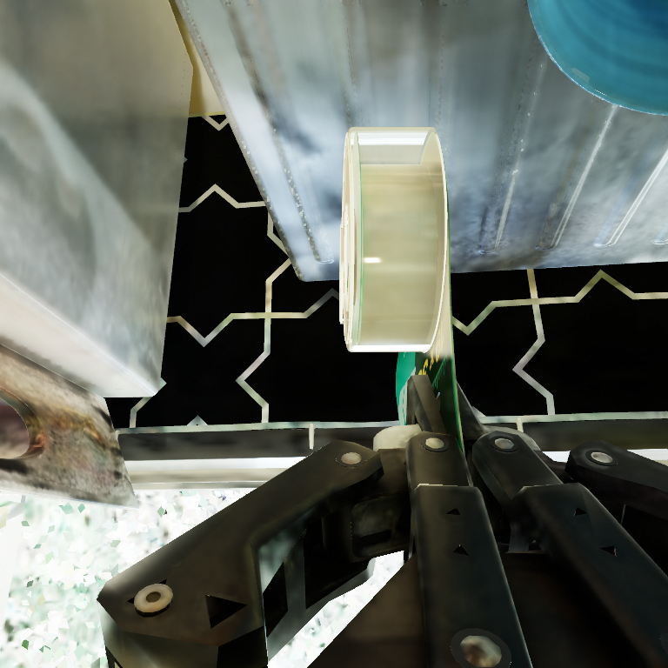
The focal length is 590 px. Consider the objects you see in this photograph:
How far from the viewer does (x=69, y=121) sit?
27.5 cm

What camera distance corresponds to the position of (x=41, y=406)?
29.3 cm

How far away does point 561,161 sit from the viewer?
0.774 feet

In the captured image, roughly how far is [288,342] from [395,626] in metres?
0.396

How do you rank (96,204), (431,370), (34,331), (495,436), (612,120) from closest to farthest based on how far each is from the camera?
1. (495,436)
2. (431,370)
3. (612,120)
4. (34,331)
5. (96,204)

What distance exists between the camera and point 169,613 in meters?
0.080

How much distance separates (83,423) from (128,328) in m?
0.059

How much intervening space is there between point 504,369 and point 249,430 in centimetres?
20.0

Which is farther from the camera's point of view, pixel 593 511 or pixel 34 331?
pixel 34 331

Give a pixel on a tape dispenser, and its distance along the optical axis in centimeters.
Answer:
(374, 233), 14.4 centimeters

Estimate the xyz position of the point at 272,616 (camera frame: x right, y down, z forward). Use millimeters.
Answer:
(-11, 50, 104)

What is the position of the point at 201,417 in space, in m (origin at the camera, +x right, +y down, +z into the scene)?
(-0.104, 0.065, 0.461)

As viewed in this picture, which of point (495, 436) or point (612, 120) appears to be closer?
point (495, 436)

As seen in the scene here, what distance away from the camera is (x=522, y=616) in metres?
0.084

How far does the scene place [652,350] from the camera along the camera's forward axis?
1.435 feet

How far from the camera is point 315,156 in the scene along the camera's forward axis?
9.18 inches

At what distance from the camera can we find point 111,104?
322mm

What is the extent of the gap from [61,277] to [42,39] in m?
0.102
